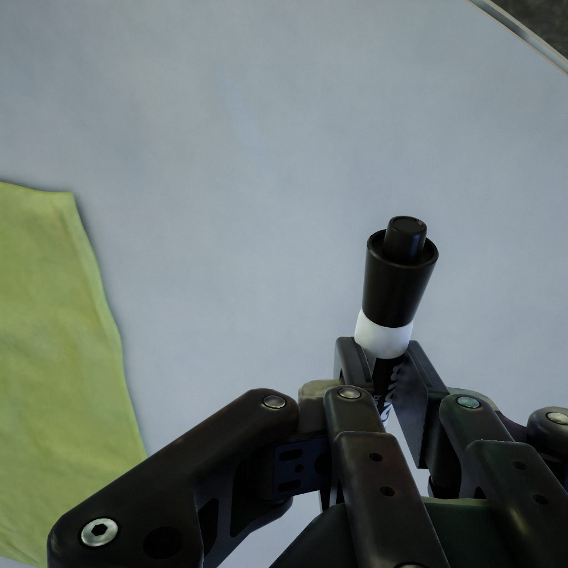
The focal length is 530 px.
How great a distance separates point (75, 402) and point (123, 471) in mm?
61

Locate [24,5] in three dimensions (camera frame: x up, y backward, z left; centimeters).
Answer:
(10.6, -20.1, 9.9)

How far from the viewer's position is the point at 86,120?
0.720 ft

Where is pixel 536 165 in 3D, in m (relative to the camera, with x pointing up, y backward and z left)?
(0.041, -0.182, -0.088)

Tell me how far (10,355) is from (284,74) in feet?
0.770

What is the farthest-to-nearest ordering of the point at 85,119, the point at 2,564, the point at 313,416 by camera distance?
1. the point at 2,564
2. the point at 85,119
3. the point at 313,416

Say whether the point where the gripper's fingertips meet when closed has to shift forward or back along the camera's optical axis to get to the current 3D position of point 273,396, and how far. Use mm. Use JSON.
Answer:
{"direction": "back", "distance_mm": 51}

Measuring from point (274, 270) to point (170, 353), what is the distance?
0.274 feet

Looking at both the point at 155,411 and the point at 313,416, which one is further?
the point at 155,411

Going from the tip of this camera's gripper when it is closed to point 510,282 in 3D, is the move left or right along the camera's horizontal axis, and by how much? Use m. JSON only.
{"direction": "right", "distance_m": 0.061}

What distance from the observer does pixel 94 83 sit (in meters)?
0.210

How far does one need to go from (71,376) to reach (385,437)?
9.85 inches

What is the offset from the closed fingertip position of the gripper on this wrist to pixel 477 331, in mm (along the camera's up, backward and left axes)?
(6, -55, -53)

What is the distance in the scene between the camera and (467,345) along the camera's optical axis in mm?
228

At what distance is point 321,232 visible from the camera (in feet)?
0.715

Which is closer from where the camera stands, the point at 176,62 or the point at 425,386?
the point at 425,386

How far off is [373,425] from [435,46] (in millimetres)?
128

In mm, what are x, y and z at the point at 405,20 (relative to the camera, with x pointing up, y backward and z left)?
(85, -170, -39)

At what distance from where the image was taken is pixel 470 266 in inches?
8.21

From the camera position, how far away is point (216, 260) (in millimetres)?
240

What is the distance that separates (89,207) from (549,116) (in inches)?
7.54

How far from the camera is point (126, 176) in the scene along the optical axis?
0.228 metres

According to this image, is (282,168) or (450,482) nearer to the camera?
(450,482)

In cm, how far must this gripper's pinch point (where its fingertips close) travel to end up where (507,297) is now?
7.8

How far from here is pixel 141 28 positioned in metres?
0.193

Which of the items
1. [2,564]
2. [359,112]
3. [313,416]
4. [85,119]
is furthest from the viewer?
[2,564]

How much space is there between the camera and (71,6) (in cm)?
19.6
